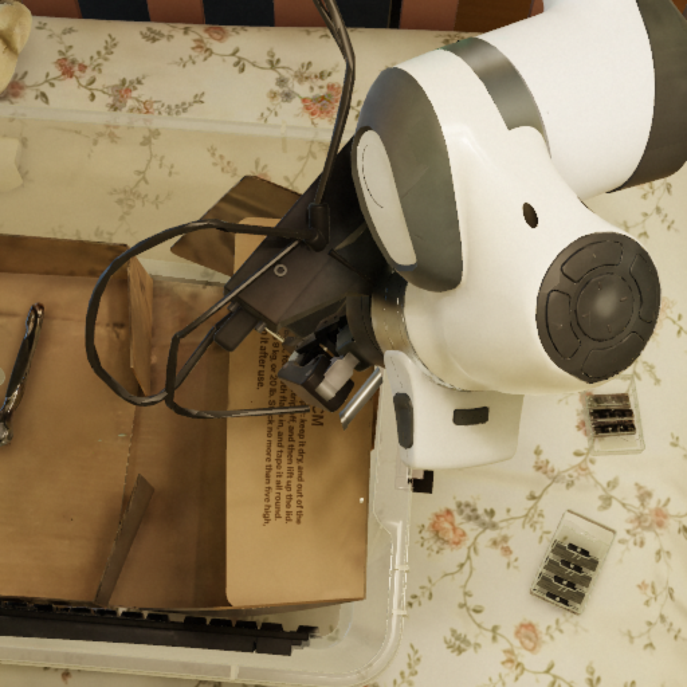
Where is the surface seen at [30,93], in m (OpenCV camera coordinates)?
(-0.277, -0.221, 1.489)

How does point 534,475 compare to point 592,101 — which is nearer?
point 592,101

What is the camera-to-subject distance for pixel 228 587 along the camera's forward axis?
1.13 meters

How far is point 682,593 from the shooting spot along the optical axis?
1.36 meters

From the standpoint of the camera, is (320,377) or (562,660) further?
(562,660)

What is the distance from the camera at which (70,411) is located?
1.40 meters

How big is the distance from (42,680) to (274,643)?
225 mm

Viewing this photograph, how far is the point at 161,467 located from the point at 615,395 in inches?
14.97

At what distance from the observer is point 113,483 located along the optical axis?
138.5 centimetres

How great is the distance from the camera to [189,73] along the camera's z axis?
4.909 ft

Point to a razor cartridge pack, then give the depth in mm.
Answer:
(583,561), 1355 mm

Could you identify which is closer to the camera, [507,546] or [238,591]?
[238,591]

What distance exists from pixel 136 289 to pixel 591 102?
0.62 m

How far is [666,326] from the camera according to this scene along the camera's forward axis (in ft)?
4.69

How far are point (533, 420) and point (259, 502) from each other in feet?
1.09

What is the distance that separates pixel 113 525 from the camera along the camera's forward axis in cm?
137.7

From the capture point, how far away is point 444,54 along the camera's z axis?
806 millimetres

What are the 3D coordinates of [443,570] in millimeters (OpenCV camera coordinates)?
(81, 184, 1360)
